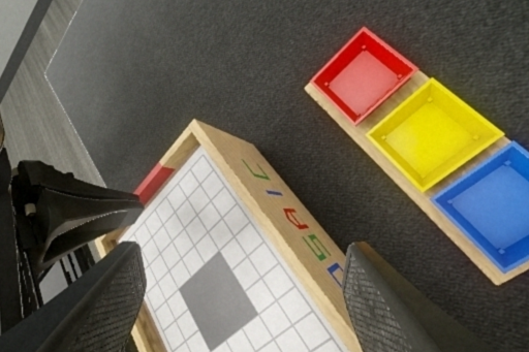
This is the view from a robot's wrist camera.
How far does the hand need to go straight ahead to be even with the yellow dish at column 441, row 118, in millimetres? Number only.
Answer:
130
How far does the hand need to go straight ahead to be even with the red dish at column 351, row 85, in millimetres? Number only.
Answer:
177
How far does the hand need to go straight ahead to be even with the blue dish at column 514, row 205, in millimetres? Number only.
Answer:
81
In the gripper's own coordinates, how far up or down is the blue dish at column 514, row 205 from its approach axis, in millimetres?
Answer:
down: 28
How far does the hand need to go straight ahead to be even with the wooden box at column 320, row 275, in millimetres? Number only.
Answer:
53
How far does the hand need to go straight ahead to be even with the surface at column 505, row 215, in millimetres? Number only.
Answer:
80
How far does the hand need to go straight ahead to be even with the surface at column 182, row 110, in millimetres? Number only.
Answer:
283
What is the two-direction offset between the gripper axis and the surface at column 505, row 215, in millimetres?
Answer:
right: 170 and down: 34
